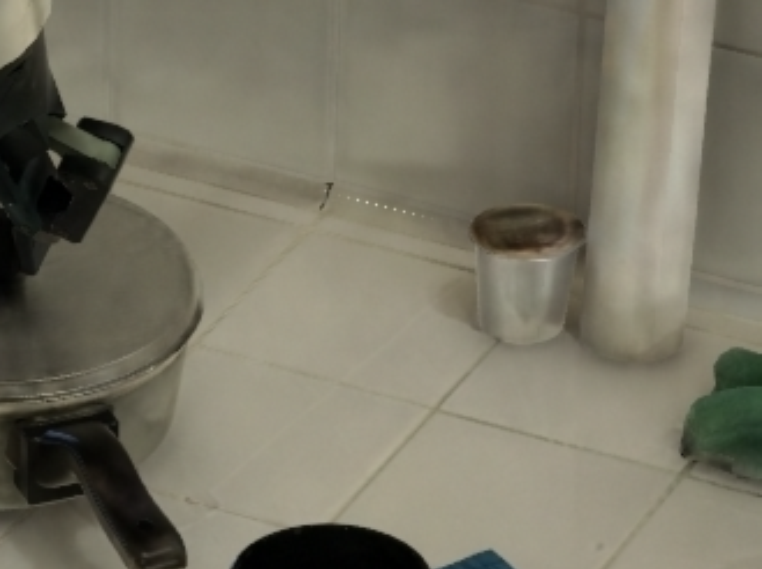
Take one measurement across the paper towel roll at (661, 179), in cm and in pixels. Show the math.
True size ≈ 4.4 cm
Edge pixels: (592, 174), (699, 183)
Size in pixels = √((699 - 592)² + (183 - 174)²) = 107 px
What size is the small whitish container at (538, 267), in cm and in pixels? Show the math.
True size ≈ 6.1 cm
Edge pixels: (526, 203), (526, 344)
Size in pixels = 344 - 203 = 141 px
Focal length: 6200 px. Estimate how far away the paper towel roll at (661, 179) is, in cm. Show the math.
Depth = focal length · true size / size in pixels = 6200 · 4.4 / 107 = 255.0 cm
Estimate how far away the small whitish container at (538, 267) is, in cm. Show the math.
Depth = focal length · true size / size in pixels = 6200 · 6.1 / 141 = 268.2 cm
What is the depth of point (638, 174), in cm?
256.4
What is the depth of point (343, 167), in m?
2.723
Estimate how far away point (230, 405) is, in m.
2.593
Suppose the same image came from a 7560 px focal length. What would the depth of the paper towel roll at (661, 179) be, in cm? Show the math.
Depth = focal length · true size / size in pixels = 7560 · 4.4 / 107 = 310.9 cm
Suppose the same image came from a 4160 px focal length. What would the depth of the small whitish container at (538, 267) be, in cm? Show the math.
Depth = focal length · true size / size in pixels = 4160 · 6.1 / 141 = 180.0 cm
